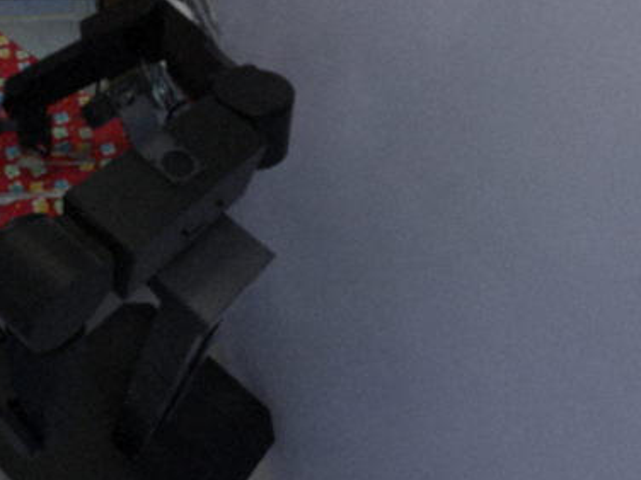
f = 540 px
whats closer to the camera pixel (91, 271) or pixel (133, 109)
=> Looking at pixel (91, 271) and pixel (133, 109), the camera sits closer to pixel (91, 271).
From the camera, how far is pixel (173, 126)? Use mm.
=> In camera coordinates, pixel (173, 126) has a depth of 665 mm.
how far apart pixel (133, 109) and pixel (292, 99)
Use mm.
=> Between pixel (133, 109) and pixel (292, 99), the distance is 240 mm.
Straight-line distance, pixel (120, 108) to pixel (183, 448)? Use mm.
=> The estimated distance from pixel (183, 448) to pixel (120, 108) is 1121 mm.
Range to pixel (120, 108)? Use mm.
=> Along the camera's viewing axis, pixel (120, 108) is 597 mm out.
